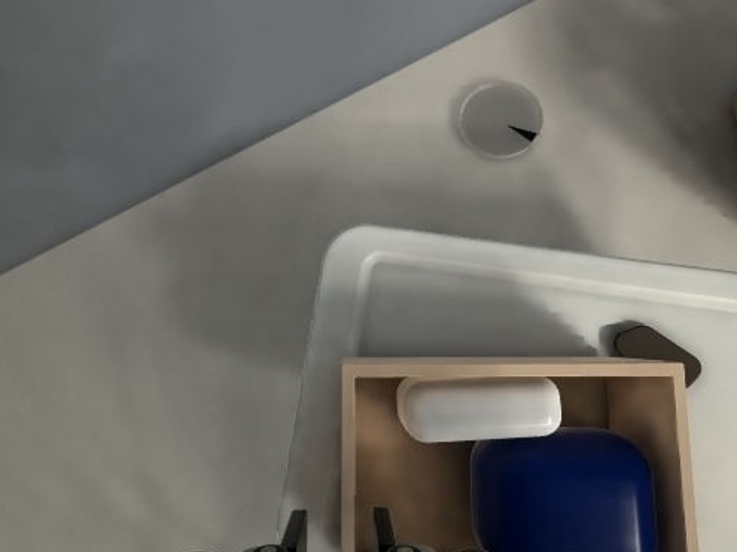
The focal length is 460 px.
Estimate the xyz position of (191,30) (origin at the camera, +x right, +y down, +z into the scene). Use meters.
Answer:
(-0.115, -0.158, 0.296)

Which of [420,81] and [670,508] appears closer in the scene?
[670,508]

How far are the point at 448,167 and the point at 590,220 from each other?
0.431 feet

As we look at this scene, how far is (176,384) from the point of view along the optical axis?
1.329 ft

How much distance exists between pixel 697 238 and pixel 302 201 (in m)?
0.343

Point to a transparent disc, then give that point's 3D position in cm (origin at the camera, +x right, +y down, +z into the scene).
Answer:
(499, 106), at (12.0, -15.7, 43.4)

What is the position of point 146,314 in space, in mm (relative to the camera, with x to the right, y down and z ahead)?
(-205, 36, 418)

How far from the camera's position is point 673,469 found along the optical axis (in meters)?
0.224

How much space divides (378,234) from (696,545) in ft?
0.730

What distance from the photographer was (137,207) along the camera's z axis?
1.436ft

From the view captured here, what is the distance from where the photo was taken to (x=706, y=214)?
40.7 centimetres

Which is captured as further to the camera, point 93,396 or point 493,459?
point 93,396

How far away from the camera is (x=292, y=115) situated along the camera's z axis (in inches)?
17.10

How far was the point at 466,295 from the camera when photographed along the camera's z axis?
0.293 m

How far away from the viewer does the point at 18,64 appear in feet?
0.850

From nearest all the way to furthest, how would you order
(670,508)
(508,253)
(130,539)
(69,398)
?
(670,508) < (508,253) < (130,539) < (69,398)

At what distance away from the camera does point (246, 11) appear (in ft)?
0.996

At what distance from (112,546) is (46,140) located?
333 mm
